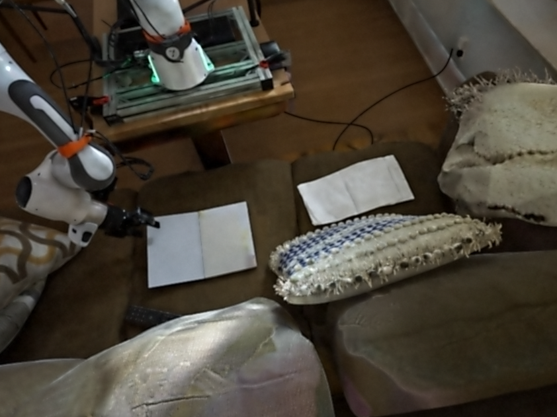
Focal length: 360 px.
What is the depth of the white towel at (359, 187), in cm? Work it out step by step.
Real size ≈ 34.8 cm
Edge pixels: (304, 204), (403, 175)
Size in the image = √((403 − 304)² + (204 − 175)²) = 103 px
Depth = focal length × real size / size in the image = 360 × 34.8 / 103 = 121.6 cm
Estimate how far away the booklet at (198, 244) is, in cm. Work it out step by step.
Real size ≈ 31.1 cm
Edge pixels: (147, 253), (251, 235)
Size in the image = √((251 − 147)² + (253 − 235)²) = 106 px
Depth = focal length × real size / size in the image = 360 × 31.1 / 106 = 105.6 cm
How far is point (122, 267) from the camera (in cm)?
110.1
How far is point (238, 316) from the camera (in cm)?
73.0
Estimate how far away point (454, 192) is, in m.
1.110
